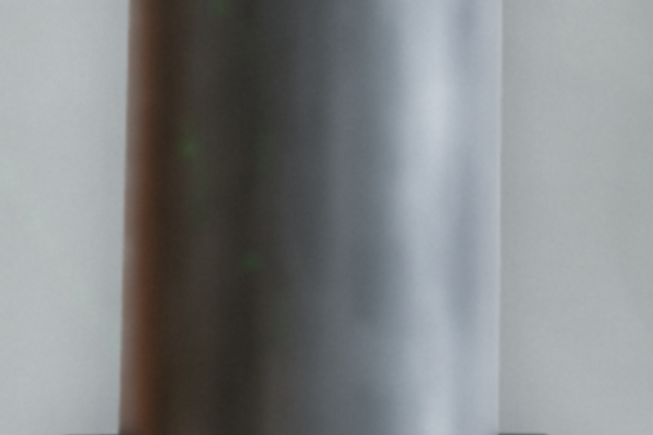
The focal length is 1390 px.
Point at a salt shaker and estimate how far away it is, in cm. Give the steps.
Position in the image: (308, 332)
Edges: (122, 251), (500, 255)
Apparent size = √((500 - 122)² + (255 - 251)²) = 378 px
Real size ≈ 3.0 cm
Distance from the camera = focal length · real size / apparent size = 1390 · 3.0 / 378 = 11.0 cm
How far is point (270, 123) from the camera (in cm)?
10.3
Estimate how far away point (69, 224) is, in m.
0.15
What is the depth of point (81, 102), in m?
0.15
